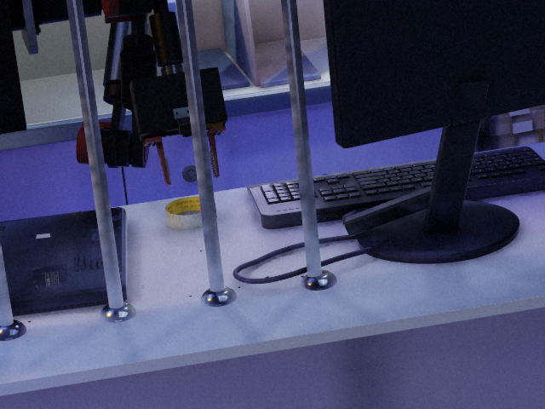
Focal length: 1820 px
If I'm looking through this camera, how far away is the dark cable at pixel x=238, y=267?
8.8 ft
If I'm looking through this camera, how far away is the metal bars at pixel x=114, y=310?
8.5 ft
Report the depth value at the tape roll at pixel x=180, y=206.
9.7 ft
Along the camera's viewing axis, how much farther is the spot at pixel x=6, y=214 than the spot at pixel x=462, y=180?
4.6 ft
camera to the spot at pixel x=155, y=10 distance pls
9.6 ft
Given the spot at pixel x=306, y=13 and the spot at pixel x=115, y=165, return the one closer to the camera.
the spot at pixel x=115, y=165
